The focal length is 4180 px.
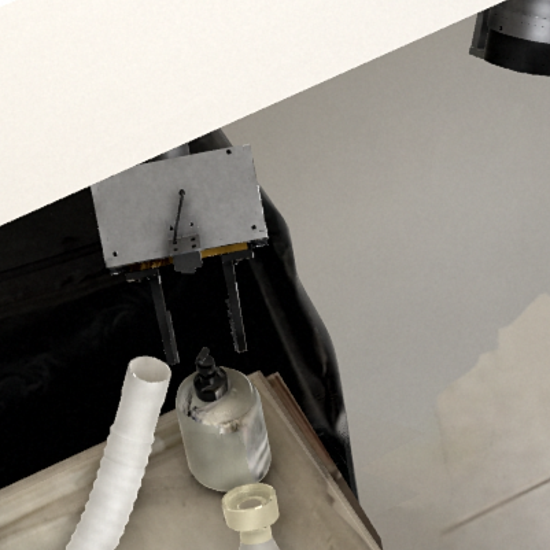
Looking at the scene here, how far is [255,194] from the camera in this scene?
361.6 centimetres

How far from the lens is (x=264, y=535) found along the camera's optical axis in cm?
368.0

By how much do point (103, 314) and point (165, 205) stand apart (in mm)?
241

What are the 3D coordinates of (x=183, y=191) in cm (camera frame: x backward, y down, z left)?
(-361.9, -7.2, 8.0)

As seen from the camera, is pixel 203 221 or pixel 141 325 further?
pixel 141 325

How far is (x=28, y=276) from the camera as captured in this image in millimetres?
3779

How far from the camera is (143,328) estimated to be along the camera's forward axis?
12.683ft

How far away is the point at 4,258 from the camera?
3789 mm

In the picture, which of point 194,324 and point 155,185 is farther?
point 194,324

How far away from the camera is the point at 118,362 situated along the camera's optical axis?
3.884 metres

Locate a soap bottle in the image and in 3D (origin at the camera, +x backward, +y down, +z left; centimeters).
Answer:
(226, 431), at (-365.7, 13.7, 4.2)

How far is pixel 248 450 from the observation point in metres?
3.686

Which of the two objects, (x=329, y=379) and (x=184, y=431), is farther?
(x=329, y=379)

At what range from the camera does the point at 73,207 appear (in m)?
3.837

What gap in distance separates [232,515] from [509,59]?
469 millimetres

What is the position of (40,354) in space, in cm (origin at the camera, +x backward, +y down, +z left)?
(-383.0, 7.3, 21.5)

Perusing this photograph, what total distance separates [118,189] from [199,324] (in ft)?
1.012

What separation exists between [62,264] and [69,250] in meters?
0.016
